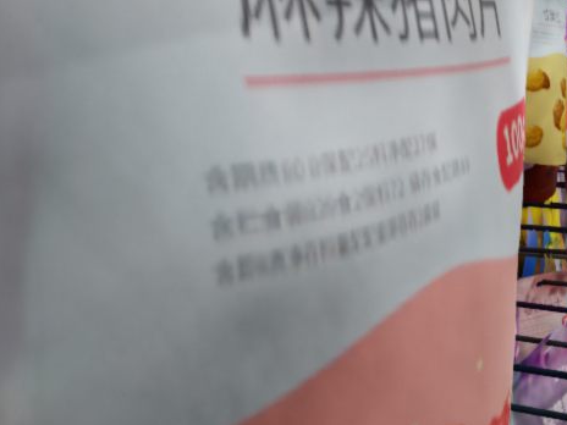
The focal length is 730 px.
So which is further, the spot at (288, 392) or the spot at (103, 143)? The spot at (288, 392).
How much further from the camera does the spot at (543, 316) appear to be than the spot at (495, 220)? Roughly 0.619m.
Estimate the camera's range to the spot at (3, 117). Roughly 0.069m.
